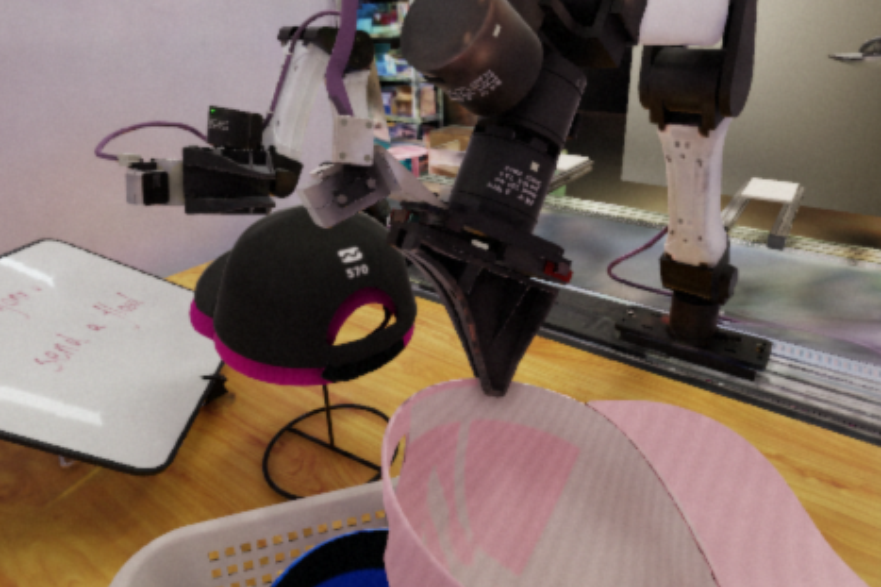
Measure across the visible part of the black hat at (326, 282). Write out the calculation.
Actual size: about 17.9 cm
Opposite edges: (207, 315), (405, 261)
Apparent size = sqrt((405 - 207)^2 + (315 - 261)^2) = 205 px
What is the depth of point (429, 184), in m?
1.562
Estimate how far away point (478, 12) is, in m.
0.255
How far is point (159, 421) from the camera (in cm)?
54.7
